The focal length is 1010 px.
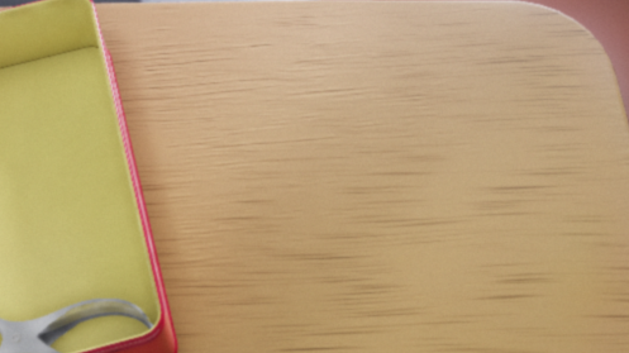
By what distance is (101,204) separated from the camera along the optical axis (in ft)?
1.998

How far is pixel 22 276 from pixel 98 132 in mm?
106

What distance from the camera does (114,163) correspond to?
2.043 ft

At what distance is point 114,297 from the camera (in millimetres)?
579

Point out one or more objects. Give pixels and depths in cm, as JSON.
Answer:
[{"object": "silver metal clip", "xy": [29, 333], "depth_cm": 54.6}]

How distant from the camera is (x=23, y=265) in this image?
590 millimetres

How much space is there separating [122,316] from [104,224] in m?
0.061

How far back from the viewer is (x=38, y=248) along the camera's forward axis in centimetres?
59.5

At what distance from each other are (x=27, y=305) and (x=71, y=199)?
0.236 ft

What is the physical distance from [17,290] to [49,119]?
0.119 meters

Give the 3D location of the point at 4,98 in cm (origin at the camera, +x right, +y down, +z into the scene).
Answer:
(-20.3, -5.1, 64.8)

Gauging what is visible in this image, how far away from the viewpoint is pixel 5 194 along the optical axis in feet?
2.012

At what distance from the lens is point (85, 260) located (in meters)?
0.591

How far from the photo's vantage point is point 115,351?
1.701 feet

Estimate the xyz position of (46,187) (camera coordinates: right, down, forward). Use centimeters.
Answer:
(-16.6, 0.7, 61.5)
